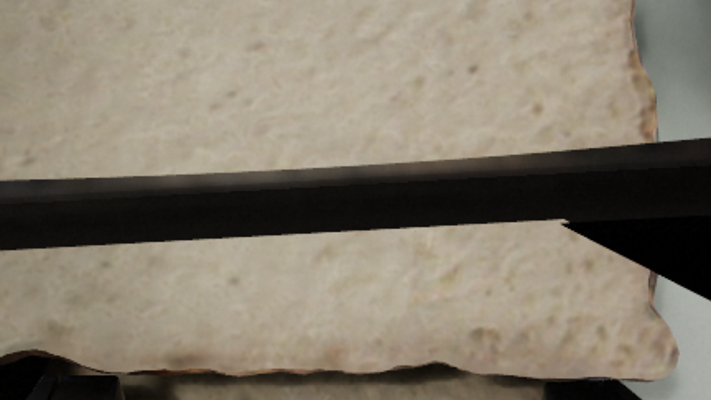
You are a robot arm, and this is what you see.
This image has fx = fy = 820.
Prompt: i need the depth for the point at (218, 170)
[millimetres] Leave out the unit.
Response: 133

Prompt: How far away does the point at (209, 10) sit from the point where this was shot in millimetres? Leave out the unit.
Response: 136

Prompt: how far away is the point at (209, 326) from the camera in this shot
[millimetres] Leave out the unit.
Response: 131

Prompt: distance from camera to the point at (621, 387) in millimetres? Leave out the unit.
Response: 135

Prompt: Can you tell how far the point at (535, 79) is from the camera in millimetres? Leave out the unit.
Response: 134

Prompt: camera to the point at (506, 9) distance pls
[millimetres] Leave out the unit.
Response: 135

Prompt: What is the distance between the camera and the point at (400, 287) in millimetres? Leave out the unit.
Response: 132

